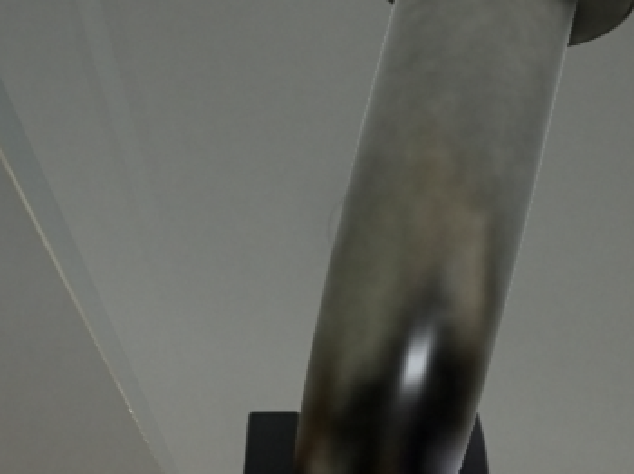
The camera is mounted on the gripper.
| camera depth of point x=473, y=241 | 0.138 m |
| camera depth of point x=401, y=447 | 0.145 m |
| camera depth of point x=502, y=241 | 0.140 m |
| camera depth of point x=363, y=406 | 0.143 m |
